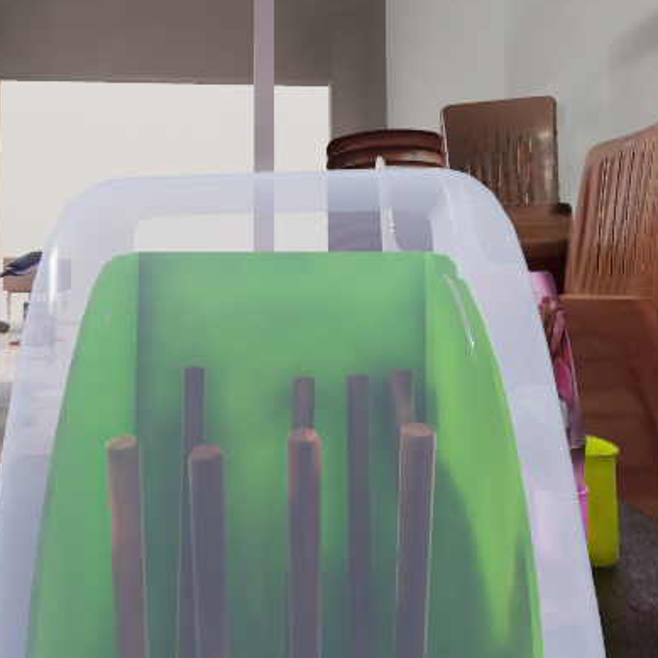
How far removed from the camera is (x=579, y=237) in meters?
1.667

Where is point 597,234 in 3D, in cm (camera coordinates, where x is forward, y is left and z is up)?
(161.5, -73.7, 28.5)

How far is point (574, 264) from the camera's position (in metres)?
1.683

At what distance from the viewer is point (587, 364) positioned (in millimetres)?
1321

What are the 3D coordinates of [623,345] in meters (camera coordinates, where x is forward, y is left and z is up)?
(1.324, -0.637, -0.016)

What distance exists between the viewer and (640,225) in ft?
4.799

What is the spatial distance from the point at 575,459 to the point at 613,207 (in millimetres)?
1302

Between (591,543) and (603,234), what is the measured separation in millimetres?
1229

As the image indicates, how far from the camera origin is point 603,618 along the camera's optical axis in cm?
50.6

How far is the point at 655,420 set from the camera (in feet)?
4.393

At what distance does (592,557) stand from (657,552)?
0.282 ft

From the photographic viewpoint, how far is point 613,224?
156.9cm

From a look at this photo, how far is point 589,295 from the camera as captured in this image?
163.6cm

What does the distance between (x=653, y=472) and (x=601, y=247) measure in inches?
23.31

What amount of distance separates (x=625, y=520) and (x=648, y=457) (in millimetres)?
740

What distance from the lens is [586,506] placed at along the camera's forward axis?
1.560ft

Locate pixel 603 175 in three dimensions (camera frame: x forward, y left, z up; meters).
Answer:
(1.602, -0.757, 0.450)
